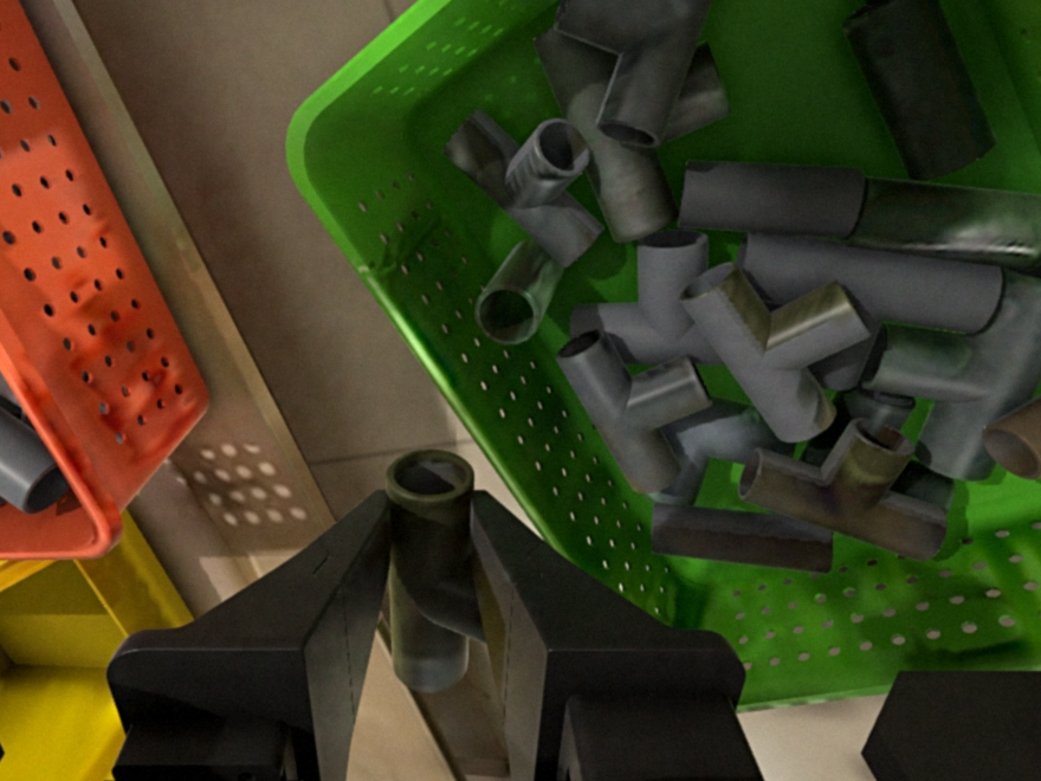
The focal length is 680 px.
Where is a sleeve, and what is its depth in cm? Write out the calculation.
Position in the image: (828, 207)
Opposite edges: (770, 232), (772, 163)
Span in the image = √((772 − 770)² + (232 − 163)²) = 69 px
Real span ≈ 2.3 cm
Distance = focal length × real span / span in the image = 680 × 2.3 / 69 = 22.7 cm
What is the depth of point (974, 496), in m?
0.269
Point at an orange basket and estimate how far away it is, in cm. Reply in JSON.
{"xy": [27, 348], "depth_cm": 20.8}
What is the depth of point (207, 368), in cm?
28.4
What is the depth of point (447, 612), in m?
0.165
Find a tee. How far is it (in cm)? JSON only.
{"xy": [840, 508], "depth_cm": 24.4}
